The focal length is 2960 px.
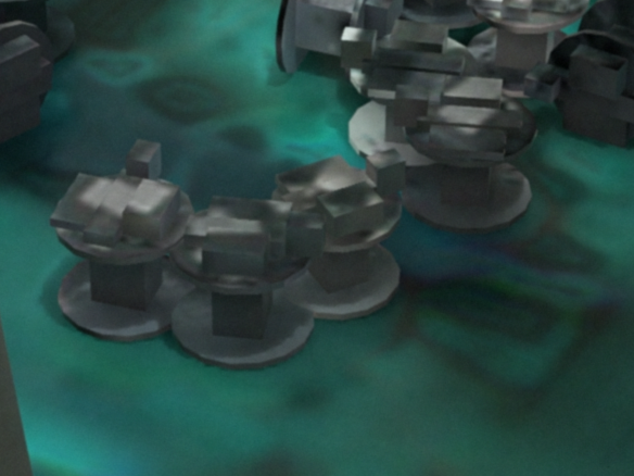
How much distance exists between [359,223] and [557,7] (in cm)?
9.7

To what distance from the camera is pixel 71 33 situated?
715 mm

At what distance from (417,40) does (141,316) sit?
9.6cm

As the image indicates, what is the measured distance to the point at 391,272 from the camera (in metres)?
0.64

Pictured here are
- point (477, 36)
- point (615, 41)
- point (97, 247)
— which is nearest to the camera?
point (97, 247)

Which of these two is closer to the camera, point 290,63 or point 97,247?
point 97,247

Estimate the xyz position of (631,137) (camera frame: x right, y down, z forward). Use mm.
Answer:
(72, -23, 682)

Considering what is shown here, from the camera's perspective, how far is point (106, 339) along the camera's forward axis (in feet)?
2.05

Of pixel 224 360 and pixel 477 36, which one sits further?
pixel 477 36

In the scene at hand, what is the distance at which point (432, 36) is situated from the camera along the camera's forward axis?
0.67 metres

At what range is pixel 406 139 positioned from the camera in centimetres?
65.3

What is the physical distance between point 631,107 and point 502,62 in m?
0.04

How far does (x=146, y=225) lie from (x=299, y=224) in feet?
0.10

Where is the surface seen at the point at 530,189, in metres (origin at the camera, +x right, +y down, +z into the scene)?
(0.048, -0.011, 0.667)

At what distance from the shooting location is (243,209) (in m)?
0.62

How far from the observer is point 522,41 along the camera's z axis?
0.70 metres

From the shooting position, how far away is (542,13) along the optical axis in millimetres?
691
